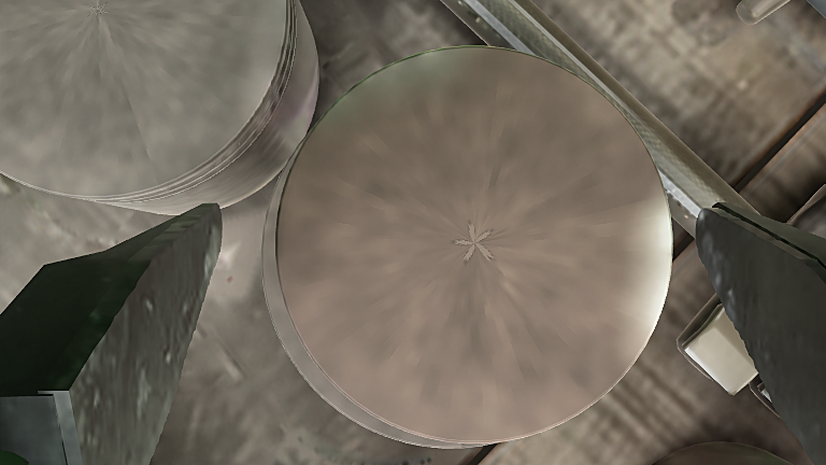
point <618, 9> up/down from approach axis (gripper frame) (inches) = up 0.5
point <27, 222> camera range (inches) = 9.1
point <285, 102> position wrt fingertips (inches) = left 1.4, up 0.1, forward 2.4
forward distance from the jaw tips along the tool axis to point <618, 9> (inches) = 4.5
Vertical TCP aim correction toward point <27, 222> (wrist cam) = down
lateral gap from the jaws to point <618, 9> (inches) = right 2.0
